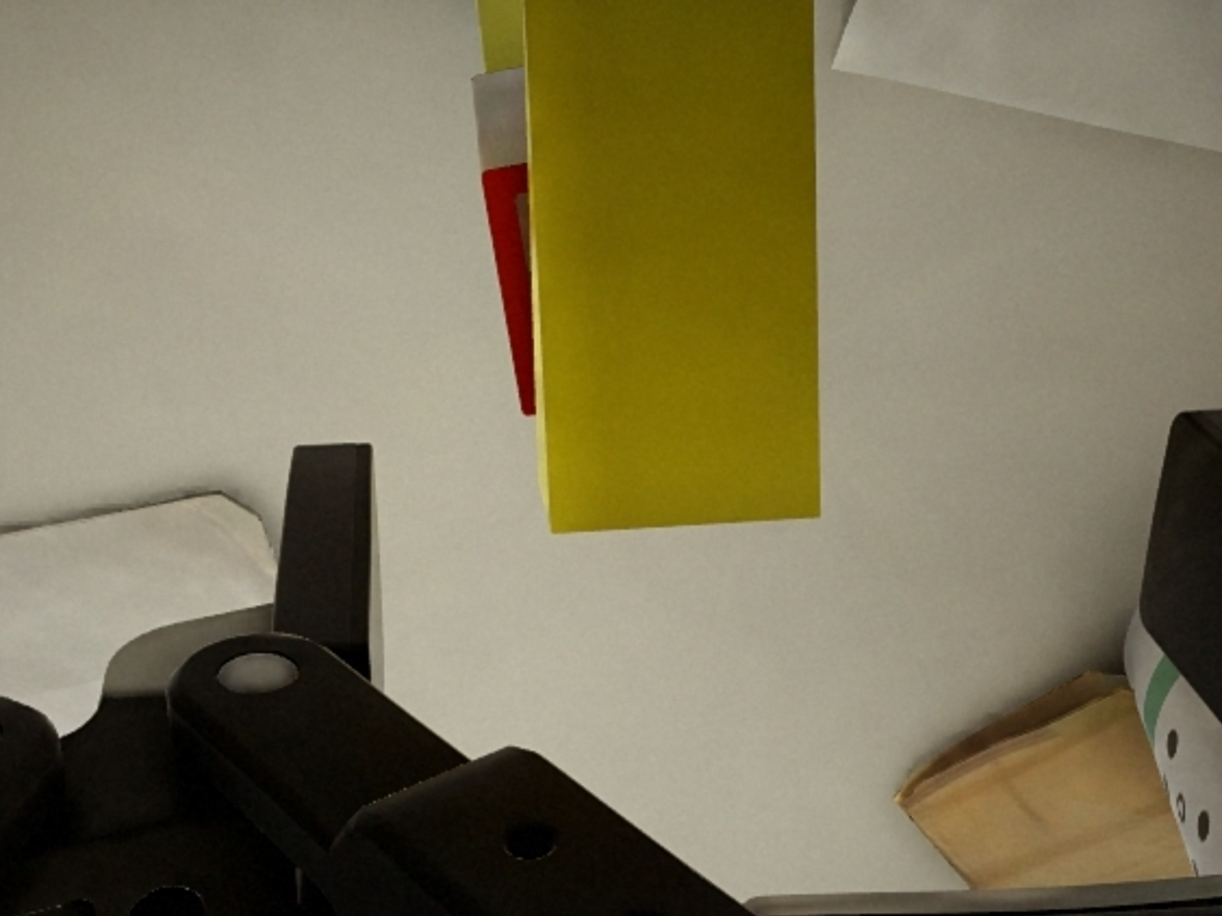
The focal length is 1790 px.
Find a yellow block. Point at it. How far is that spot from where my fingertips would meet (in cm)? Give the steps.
Where the fingertips would meet: pixel (748, 498), depth ≈ 16.9 cm
Yellow block: pixel (621, 331), depth ≈ 18.6 cm
Ahead = object depth − fingertip depth = 18.6 − 16.9 = 1.7 cm
Right of the fingertips ≈ -1.0 cm
Down from the fingertips ≈ -1.9 cm
Straight-line distance = √(ahead² + right² + down²) = √(1.7² + (-1.0)² + (-1.9)²) = 2.7 cm
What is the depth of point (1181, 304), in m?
0.369
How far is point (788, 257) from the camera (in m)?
0.184
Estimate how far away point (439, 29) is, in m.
0.333
